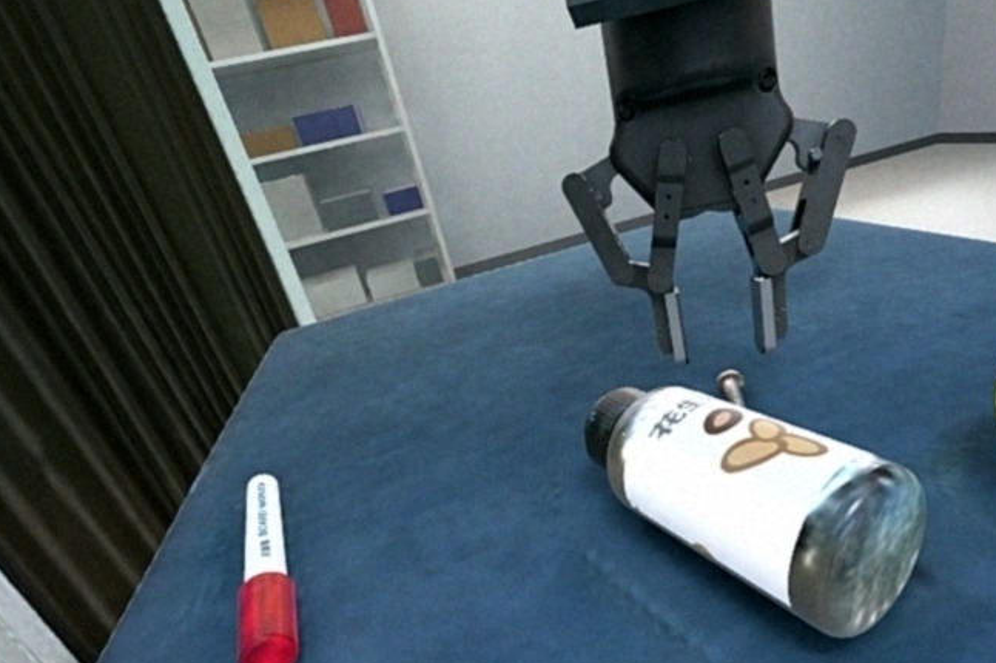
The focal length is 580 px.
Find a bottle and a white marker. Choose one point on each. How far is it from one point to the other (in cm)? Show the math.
Bottle: pixel (784, 541), depth ≈ 16.8 cm
White marker: pixel (259, 540), depth ≈ 26.3 cm
Difference in the image plane ≈ 20.6 cm
Depth difference = 26.3 − 16.8 = 9.5 cm
Straight-line distance = √(difference in the image plane² + depth difference²) = √(20.6² + 9.5²) = 22.7 cm
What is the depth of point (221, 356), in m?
0.785
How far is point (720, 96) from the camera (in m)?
0.257
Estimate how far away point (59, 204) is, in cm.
58.4
